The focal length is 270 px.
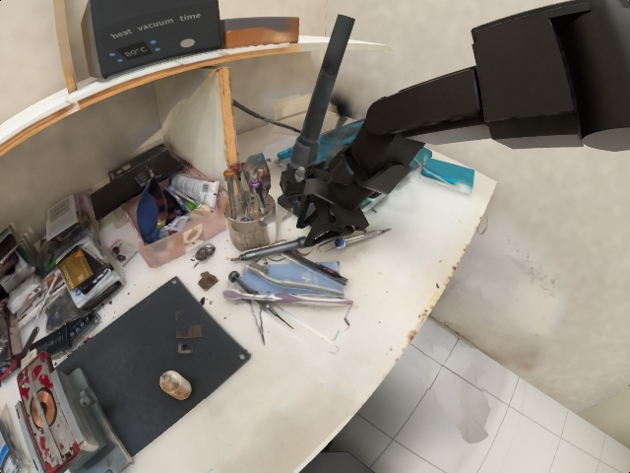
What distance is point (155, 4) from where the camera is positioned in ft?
0.69

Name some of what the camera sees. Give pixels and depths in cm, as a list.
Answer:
- grey microscope stand [302,159]: 43.7 cm
- white purple toothbrush [334,303]: 37.5 cm
- dark grey mat [144,331]: 32.3 cm

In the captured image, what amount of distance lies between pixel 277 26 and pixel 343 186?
0.973 ft

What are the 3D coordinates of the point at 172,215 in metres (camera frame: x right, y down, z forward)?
(-0.260, -0.039, 0.449)

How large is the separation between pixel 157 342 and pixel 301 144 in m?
0.37

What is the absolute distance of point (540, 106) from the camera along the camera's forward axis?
0.13 metres

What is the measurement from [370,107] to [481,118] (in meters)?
0.14

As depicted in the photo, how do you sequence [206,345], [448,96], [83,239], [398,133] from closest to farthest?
[448,96]
[398,133]
[206,345]
[83,239]

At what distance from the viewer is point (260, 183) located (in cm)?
36.1

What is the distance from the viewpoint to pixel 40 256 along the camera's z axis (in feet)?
1.27

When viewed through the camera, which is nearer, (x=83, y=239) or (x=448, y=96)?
(x=448, y=96)

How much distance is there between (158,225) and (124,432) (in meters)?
0.32

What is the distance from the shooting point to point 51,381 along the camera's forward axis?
0.18 metres

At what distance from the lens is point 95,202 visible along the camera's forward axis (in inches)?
16.21

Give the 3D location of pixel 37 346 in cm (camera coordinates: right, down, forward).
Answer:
(-45.7, 18.1, 25.0)

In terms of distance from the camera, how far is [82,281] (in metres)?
0.32

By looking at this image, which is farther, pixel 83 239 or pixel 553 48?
pixel 83 239

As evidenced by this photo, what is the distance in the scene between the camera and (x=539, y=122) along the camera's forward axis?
13.7 cm
